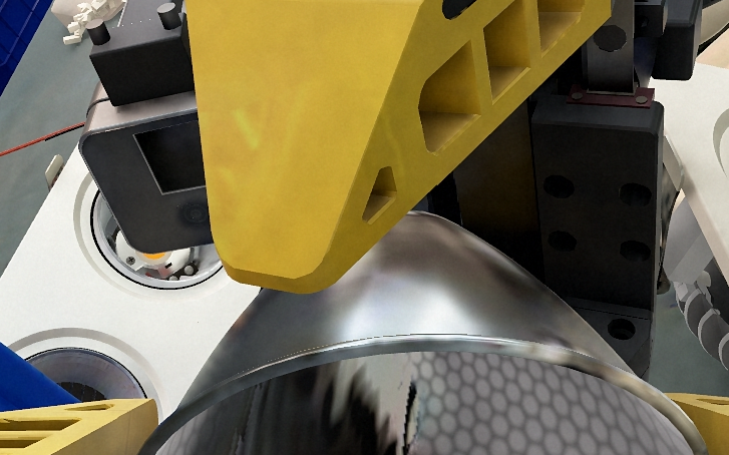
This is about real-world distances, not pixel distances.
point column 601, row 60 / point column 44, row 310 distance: 0.405 m
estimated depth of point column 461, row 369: 0.154 m
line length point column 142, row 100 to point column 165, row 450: 0.102 m
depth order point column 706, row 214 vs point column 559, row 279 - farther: Point column 706, row 214
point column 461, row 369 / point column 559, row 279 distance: 0.055 m
